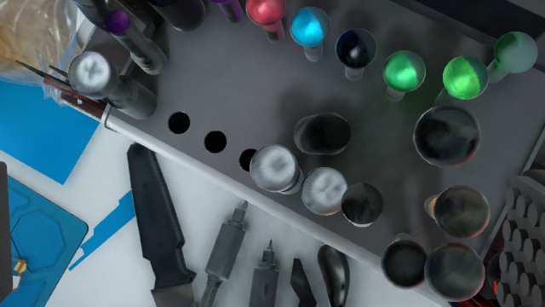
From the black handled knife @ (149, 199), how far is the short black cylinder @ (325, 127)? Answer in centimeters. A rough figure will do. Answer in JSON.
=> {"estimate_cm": 16}
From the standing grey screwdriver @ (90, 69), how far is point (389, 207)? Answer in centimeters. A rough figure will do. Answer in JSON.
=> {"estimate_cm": 15}
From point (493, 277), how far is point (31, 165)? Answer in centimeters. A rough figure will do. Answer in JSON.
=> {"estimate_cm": 29}
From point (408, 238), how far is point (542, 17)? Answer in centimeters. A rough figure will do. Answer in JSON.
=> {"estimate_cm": 11}
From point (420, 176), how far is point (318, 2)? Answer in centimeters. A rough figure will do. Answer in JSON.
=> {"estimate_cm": 10}
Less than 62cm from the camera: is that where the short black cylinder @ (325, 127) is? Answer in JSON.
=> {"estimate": true}
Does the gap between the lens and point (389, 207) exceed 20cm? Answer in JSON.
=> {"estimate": true}
